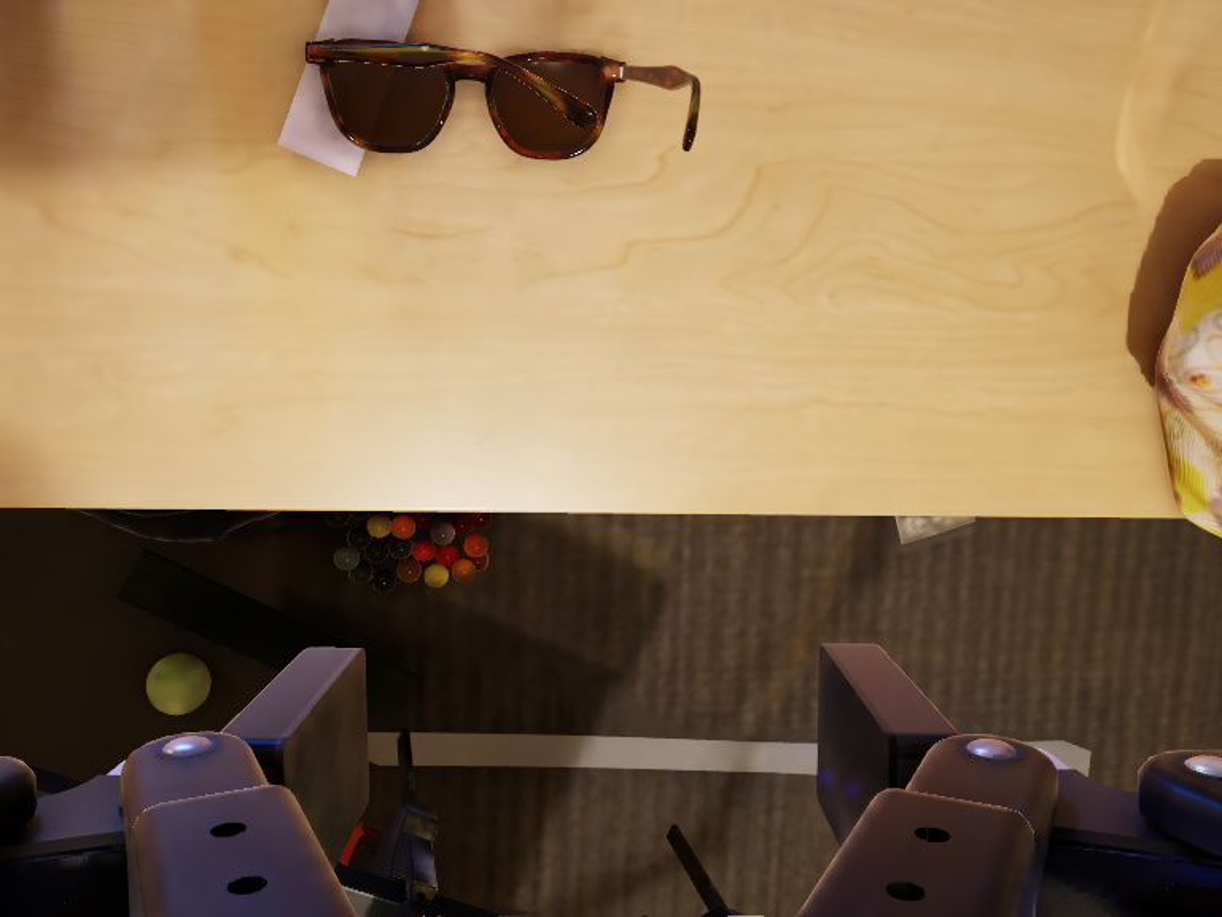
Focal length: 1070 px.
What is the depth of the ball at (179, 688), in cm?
115.6
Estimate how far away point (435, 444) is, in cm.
50.2
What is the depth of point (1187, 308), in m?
0.537
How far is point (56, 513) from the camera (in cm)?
116.3
